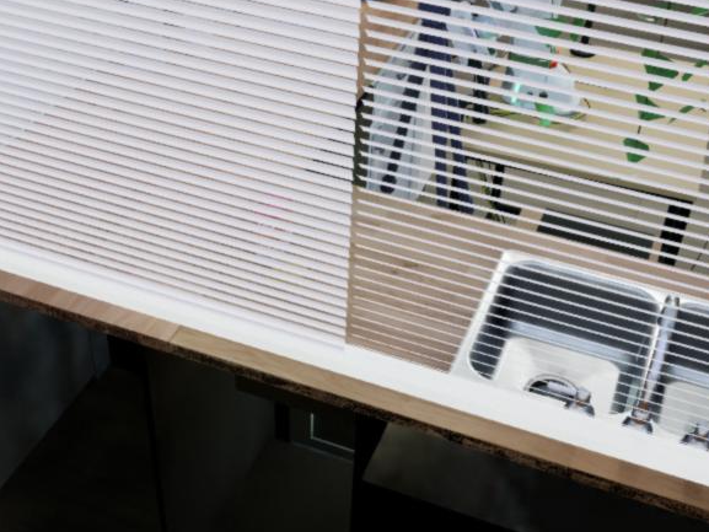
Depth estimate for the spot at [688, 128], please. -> The distance between the lens and the spot at [688, 128] is 9.2 ft.
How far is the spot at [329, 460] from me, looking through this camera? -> The depth of the spot at [329, 460] is 9.2 ft.
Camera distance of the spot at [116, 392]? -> By my estimate, the spot at [116, 392] is 10.0 ft from the camera.
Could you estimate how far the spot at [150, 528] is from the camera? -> Relative to the camera, the spot at [150, 528] sits at a depth of 8.8 ft.
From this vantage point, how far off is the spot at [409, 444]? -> The spot at [409, 444] lies at roughly 6.6 ft from the camera.
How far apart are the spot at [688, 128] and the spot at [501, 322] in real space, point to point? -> A straight line from the spot at [688, 128] to the spot at [501, 322] would be 3.2 ft long.
